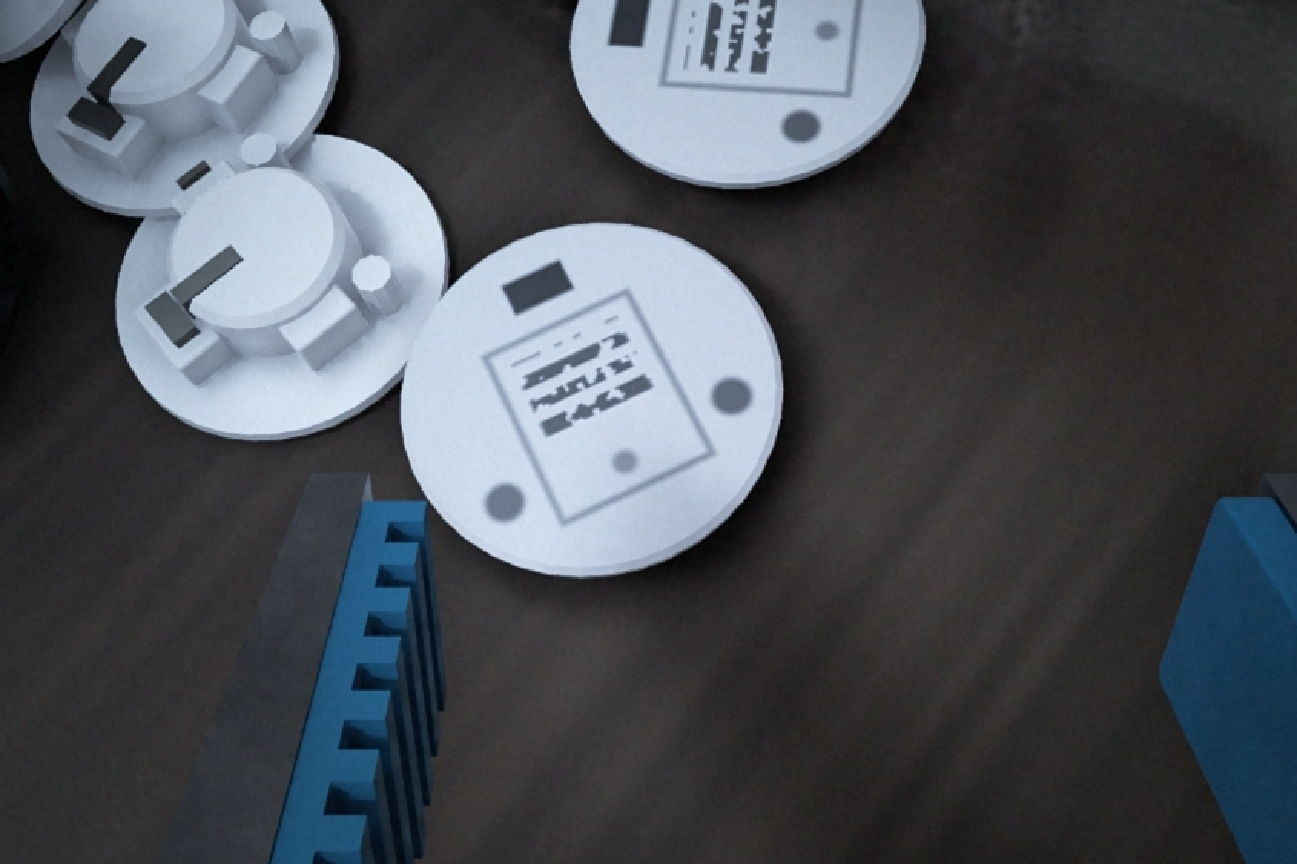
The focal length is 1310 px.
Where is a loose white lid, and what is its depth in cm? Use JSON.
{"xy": [206, 330], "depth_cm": 14.2}
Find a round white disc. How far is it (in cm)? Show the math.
Location: (582, 395)
Edge pixels: (459, 532), (725, 267)
Size in the image = sqrt((725 - 459)^2 + (532 - 267)^2) = 375 px
True size ≈ 3.8 cm
Depth = focal length * true size / size in the image = 1310 * 3.8 / 375 = 13.3 cm
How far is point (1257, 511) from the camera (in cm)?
7.9
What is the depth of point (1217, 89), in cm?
14.7
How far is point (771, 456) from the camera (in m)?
0.14
